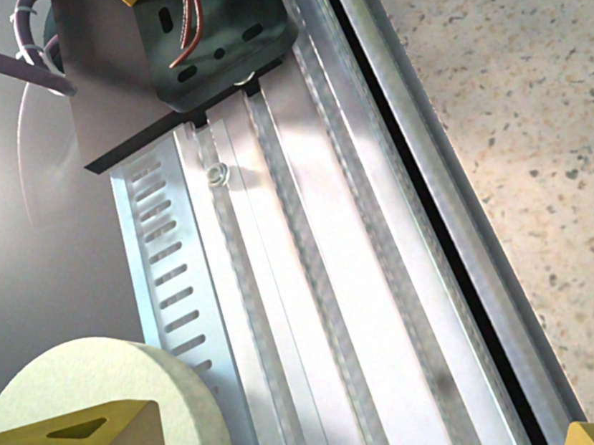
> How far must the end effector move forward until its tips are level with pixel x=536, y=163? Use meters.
0.147 meters
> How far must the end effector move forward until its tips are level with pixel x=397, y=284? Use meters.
0.139 meters
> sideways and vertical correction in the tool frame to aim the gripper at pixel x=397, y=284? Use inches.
right 0.4 inches, down 2.5 inches
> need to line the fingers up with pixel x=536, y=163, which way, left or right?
right
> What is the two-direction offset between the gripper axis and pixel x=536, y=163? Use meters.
right 0.058 meters, down 0.014 meters
